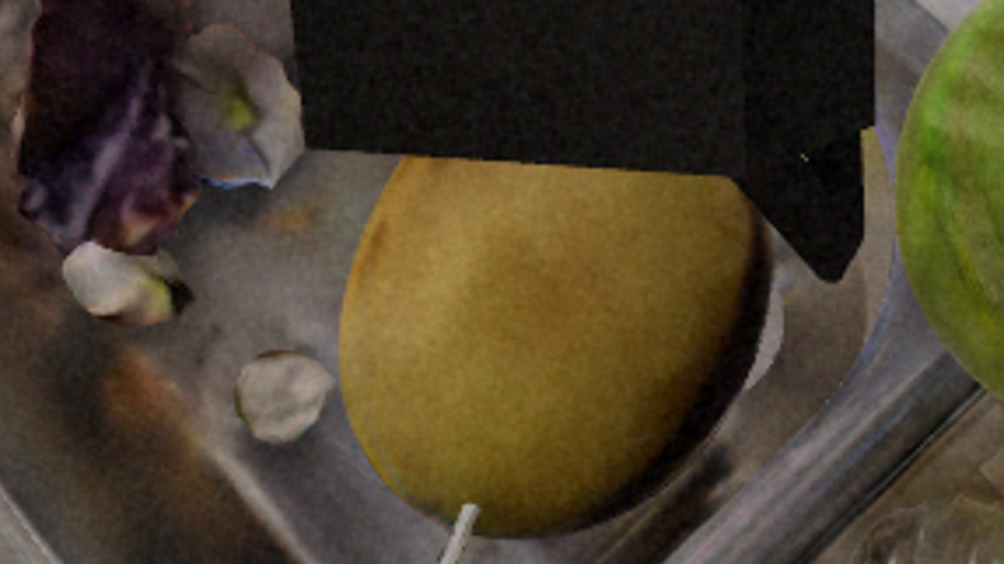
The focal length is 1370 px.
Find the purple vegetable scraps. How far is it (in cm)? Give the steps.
Pixel: (106, 173)
Edge pixels: (52, 243), (188, 136)
Size in pixels = √((188 − 52)² + (243 − 136)²) = 173 px
Physical size ≈ 8.3 cm
Distance = focal length × physical size / size in pixels = 1370 × 8.3 / 173 = 65.7 cm
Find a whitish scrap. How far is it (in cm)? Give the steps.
Pixel: (274, 411)
Edge pixels: (259, 438), (301, 354)
Size in pixels = √((301 − 259)² + (438 − 354)²) = 94 px
Physical size ≈ 4.3 cm
Distance = focal length × physical size / size in pixels = 1370 × 4.3 / 94 = 62.7 cm
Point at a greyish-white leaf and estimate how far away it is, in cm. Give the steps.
Pixel: (264, 127)
Edge pixels: (197, 35), (272, 186)
Size in pixels = √((272 − 197)² + (186 − 35)²) = 169 px
Physical size ≈ 8.7 cm
Distance = focal length × physical size / size in pixels = 1370 × 8.7 / 169 = 70.5 cm
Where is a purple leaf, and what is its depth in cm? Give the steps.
Pixel: (124, 36)
Edge pixels: (28, 44), (170, 76)
Size in pixels = √((170 − 28)² + (76 − 44)²) = 146 px
Physical size ≈ 6.9 cm
Distance = focal length × physical size / size in pixels = 1370 × 6.9 / 146 = 64.7 cm
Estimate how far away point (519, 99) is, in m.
0.104
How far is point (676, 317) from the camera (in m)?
0.515
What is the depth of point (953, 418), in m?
0.425
